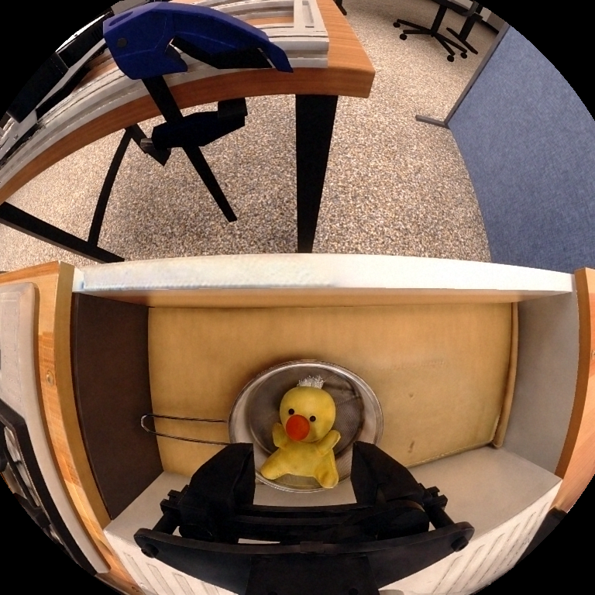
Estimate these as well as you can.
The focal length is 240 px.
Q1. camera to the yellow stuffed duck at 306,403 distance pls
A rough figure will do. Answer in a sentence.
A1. The depth is 0.13 metres.

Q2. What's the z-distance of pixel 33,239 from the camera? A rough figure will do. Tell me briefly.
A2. Roughly 0.65 metres from the viewpoint.

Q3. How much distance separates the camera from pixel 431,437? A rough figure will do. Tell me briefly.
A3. 0.16 metres from the camera.

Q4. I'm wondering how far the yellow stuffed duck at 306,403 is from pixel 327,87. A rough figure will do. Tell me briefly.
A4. Roughly 0.20 metres.

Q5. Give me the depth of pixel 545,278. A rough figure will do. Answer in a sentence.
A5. I'd say 0.09 metres.

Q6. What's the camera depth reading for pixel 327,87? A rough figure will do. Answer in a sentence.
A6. The camera is 0.11 metres from pixel 327,87.

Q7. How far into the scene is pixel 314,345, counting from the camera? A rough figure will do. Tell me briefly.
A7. Depth: 0.16 metres.

